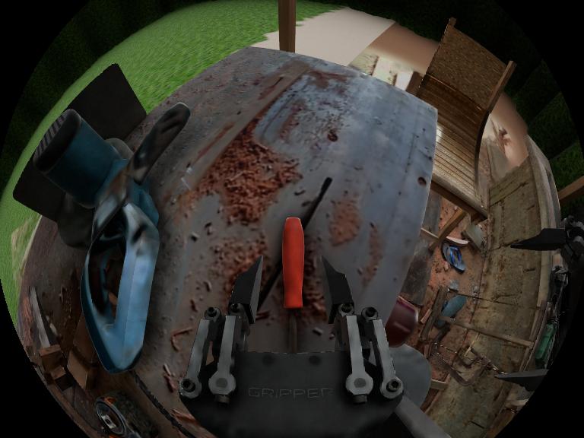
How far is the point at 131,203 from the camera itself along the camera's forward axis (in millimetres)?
172

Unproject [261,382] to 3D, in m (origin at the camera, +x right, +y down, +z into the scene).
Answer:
(-0.012, 0.066, 0.063)

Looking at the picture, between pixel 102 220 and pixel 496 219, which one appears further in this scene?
pixel 496 219

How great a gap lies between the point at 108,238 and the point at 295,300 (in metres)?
0.21

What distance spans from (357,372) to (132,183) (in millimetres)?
260

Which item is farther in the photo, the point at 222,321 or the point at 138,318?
the point at 138,318

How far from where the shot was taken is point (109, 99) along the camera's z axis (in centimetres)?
19.6

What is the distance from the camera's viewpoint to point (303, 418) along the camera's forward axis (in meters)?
0.05

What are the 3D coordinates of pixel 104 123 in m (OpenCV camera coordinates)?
(-0.311, -0.159, 0.213)

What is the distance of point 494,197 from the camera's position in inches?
44.76

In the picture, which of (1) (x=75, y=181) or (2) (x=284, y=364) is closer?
(2) (x=284, y=364)

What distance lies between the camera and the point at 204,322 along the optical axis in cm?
8.3

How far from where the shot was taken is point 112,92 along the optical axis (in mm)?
193

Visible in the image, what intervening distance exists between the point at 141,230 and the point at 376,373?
0.21 m

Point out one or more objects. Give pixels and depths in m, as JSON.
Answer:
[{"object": "blue flip flop", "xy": [448, 251], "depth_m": 1.073}, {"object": "wooden chair", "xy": [452, 164], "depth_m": 0.790}, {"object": "blue circular saw", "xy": [94, 180], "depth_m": 0.165}]

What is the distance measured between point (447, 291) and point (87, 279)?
1.46m

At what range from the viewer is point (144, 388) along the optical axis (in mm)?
115

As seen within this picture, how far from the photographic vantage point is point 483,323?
0.76 meters
